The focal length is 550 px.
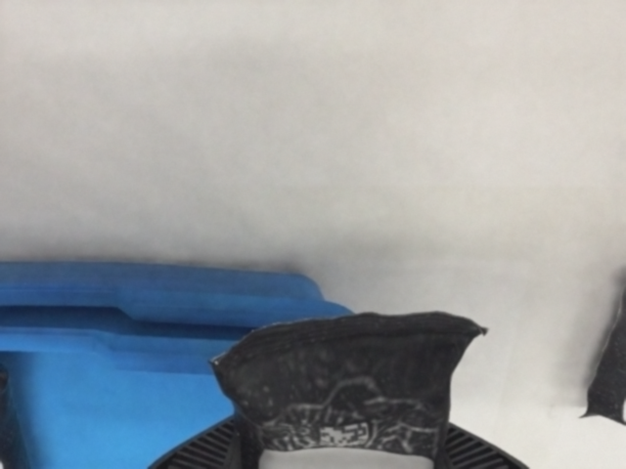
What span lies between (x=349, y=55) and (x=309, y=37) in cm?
2.2

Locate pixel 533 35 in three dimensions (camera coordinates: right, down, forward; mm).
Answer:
(112, -101, 279)

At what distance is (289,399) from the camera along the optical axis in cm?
16.2

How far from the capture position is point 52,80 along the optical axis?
28.8 centimetres

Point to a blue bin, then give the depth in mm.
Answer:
(105, 287), 270 mm

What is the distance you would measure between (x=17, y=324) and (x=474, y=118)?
0.257 m

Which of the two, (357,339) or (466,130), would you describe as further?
(466,130)

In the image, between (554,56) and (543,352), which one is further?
(543,352)

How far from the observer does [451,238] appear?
0.334 metres

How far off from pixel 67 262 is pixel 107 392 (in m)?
0.085

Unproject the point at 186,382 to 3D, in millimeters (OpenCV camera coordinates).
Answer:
(-78, 91, 339)

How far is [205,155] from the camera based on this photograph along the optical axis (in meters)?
0.308

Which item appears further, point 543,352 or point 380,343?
point 543,352

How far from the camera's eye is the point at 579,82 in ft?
0.952

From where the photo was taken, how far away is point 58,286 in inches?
10.62

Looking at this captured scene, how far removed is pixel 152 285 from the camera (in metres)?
0.301

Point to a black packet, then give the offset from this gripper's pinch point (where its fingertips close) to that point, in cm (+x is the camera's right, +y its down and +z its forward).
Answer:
(299, 409), offset (-1.1, -2.4, -4.7)

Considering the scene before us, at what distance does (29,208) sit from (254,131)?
0.464 feet

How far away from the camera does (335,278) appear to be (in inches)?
13.64
